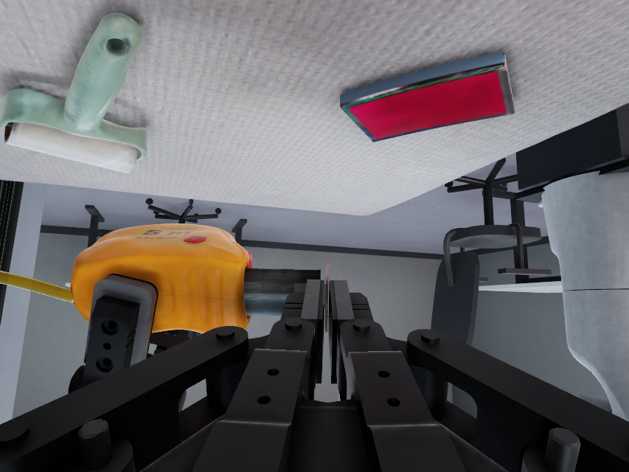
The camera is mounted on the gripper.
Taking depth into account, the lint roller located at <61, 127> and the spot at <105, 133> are 3.0 cm apart.
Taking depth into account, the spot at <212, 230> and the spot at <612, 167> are 48.2 cm apart.
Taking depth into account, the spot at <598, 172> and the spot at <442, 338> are 48.9 cm apart.
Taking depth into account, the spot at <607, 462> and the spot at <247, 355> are 8.0 cm apart.
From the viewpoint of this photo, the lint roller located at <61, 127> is 32.0 cm away.
